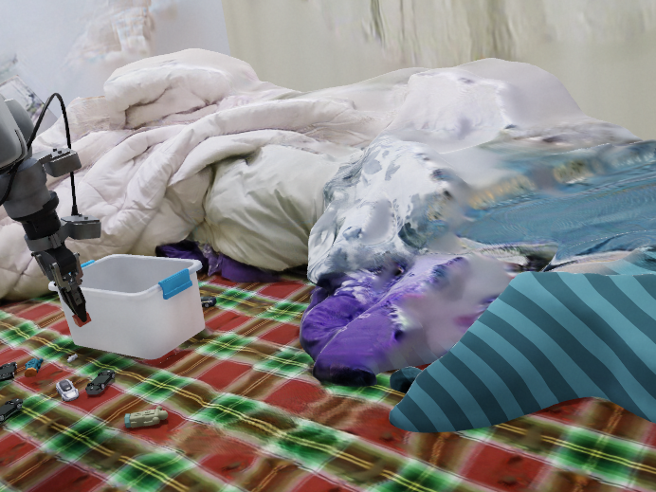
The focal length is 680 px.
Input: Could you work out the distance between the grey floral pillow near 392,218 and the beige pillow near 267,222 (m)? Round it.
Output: 0.3 m
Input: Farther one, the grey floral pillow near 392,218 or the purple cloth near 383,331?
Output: the grey floral pillow
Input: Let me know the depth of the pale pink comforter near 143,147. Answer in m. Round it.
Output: 1.6 m
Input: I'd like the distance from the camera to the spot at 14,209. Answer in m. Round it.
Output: 0.9 m
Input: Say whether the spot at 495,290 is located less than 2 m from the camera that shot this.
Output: yes
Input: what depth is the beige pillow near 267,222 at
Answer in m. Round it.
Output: 1.4 m
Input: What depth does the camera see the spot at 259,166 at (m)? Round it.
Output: 1.4 m
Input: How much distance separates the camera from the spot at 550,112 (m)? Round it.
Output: 1.6 m
